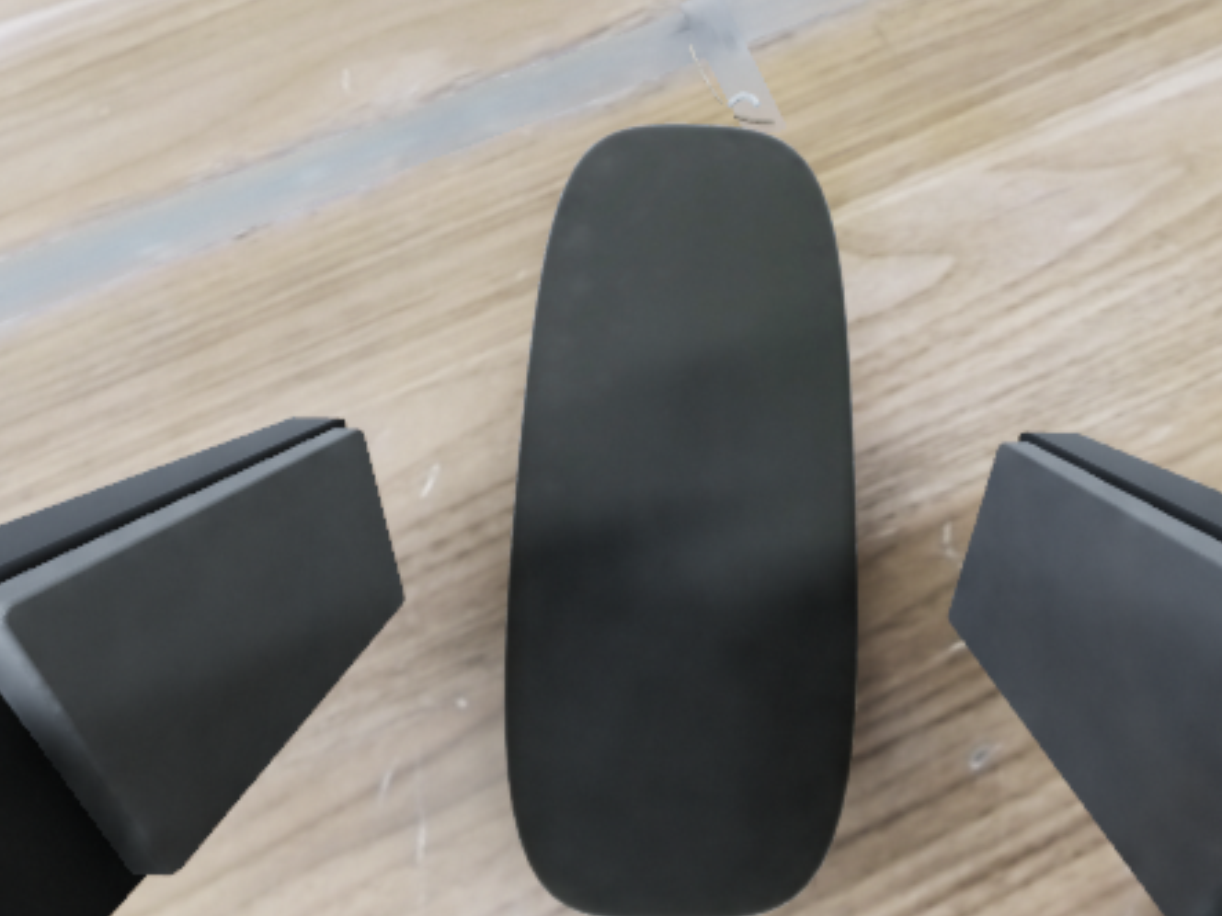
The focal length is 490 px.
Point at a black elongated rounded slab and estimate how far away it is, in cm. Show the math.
Position in the image: (668, 721)
Opposite edges: (513, 522), (857, 522)
Size in pixels = 857 - 513 = 344 px
True size ≈ 6.2 cm
Distance = focal length · true size / size in pixels = 490 · 6.2 / 344 = 8.8 cm
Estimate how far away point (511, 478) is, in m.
0.127
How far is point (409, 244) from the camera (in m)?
0.142
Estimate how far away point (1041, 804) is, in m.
0.109
